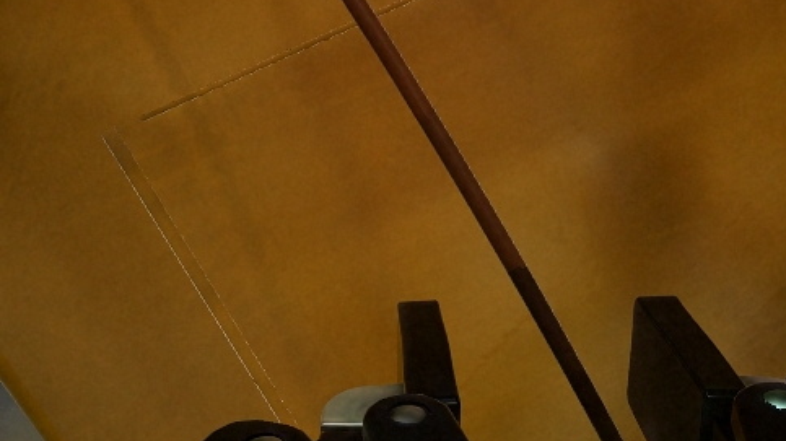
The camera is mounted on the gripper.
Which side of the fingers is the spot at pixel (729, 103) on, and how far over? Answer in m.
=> right by 0.102 metres
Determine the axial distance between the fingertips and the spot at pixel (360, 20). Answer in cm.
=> 4.3 centimetres
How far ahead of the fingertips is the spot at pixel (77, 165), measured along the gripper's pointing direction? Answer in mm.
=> 131 millimetres
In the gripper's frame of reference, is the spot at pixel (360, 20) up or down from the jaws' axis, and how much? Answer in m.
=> up by 0.050 metres
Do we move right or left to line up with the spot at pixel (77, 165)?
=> left
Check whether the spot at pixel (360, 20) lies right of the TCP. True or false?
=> false
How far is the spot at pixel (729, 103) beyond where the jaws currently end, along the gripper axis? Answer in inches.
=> 7.5 inches
